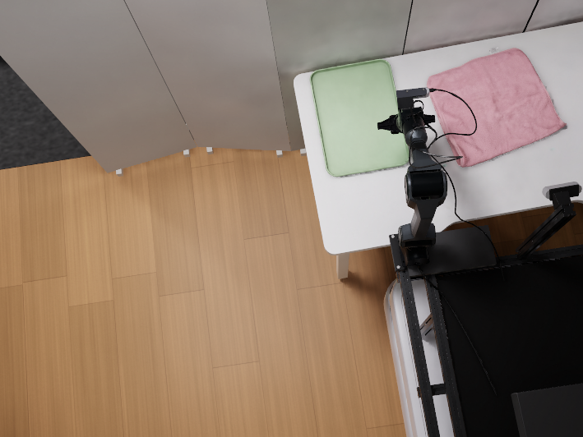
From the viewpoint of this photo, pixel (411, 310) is 2.2 meters away.
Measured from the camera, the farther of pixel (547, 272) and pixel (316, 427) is pixel (316, 427).
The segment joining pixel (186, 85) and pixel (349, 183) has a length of 0.7 meters.
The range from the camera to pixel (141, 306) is 3.0 meters.
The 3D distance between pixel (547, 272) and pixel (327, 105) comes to 0.8 meters.
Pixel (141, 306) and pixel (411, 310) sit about 1.3 meters from each other.
